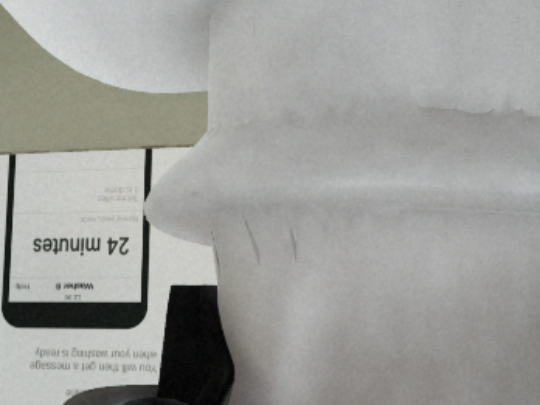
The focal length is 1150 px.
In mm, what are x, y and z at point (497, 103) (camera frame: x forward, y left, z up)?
(132, -26, 11)

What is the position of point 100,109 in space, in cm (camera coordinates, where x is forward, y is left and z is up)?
(94.8, 14.0, 7.7)

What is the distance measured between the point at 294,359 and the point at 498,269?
2.6cm

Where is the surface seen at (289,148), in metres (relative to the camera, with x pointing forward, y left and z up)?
(0.129, -0.002, 0.006)

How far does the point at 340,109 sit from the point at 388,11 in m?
0.013

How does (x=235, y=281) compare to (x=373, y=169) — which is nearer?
(x=373, y=169)

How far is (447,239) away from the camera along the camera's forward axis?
0.130m

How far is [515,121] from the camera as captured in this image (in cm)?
13.1

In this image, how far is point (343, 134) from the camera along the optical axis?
128 mm

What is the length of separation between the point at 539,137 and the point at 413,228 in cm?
1.7

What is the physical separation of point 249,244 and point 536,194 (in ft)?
0.121

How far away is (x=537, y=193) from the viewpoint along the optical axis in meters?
0.122

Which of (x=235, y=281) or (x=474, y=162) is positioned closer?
(x=474, y=162)

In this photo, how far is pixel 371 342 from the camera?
13.2cm

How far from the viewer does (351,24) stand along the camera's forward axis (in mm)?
134

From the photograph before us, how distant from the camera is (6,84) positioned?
975 mm

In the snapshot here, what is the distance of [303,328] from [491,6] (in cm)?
4.3

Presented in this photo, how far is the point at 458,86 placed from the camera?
13.1 centimetres

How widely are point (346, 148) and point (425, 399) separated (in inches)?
1.15

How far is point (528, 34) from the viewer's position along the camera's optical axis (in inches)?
5.32
